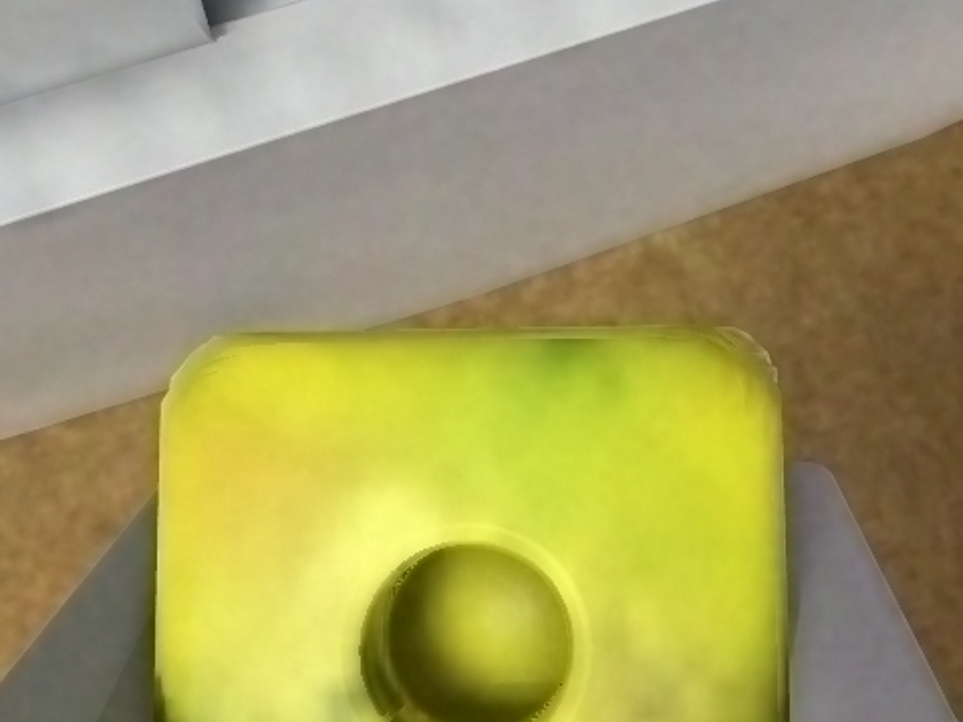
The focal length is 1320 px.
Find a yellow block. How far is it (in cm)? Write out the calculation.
Location: (573, 622)
Opposite edges: (155, 646), (787, 646)
Size in pixels = 787 - 155 = 632 px
True size ≈ 3.5 cm
Distance from the camera = focal length × true size / size in pixels = 1320 × 3.5 / 632 = 7.3 cm
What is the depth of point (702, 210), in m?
0.421
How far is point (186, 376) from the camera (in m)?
0.078
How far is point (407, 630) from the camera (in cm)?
8.2
